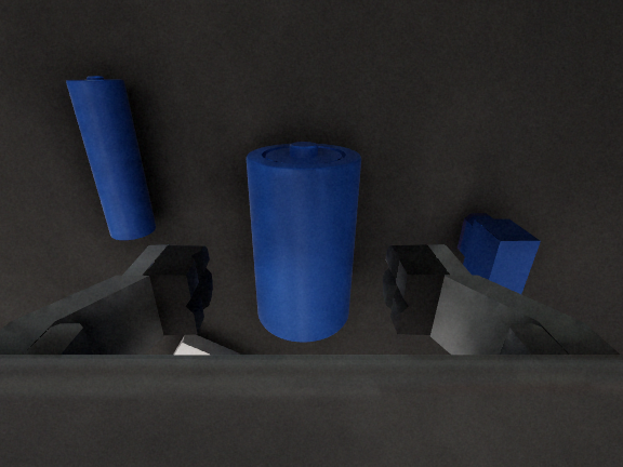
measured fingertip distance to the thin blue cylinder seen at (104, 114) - 7.1 cm
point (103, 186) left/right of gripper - Left
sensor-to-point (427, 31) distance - 9.8 cm
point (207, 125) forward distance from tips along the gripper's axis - 3.5 cm
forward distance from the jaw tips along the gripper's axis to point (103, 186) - 1.8 cm
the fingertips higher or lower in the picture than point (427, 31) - Lower
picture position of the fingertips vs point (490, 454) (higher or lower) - Higher
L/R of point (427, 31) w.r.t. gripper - Right
